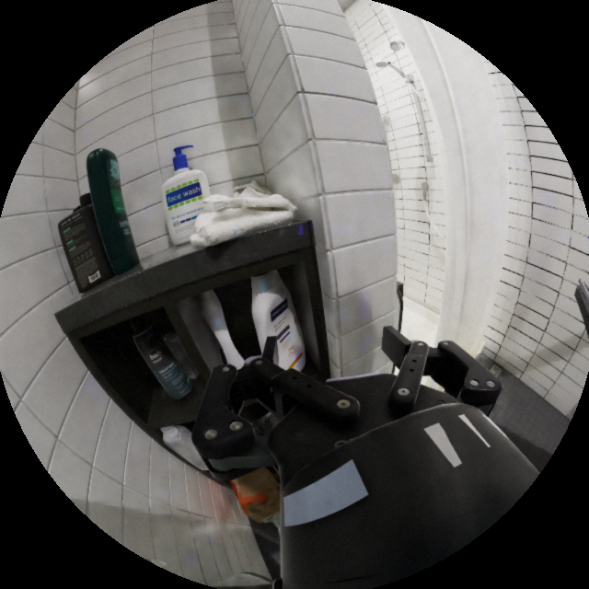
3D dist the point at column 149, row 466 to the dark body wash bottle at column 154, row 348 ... 27.3 centimetres
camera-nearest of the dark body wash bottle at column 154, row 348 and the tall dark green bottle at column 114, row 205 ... the tall dark green bottle
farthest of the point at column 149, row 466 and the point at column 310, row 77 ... the point at column 149, row 466
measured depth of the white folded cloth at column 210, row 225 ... 24.1 centimetres
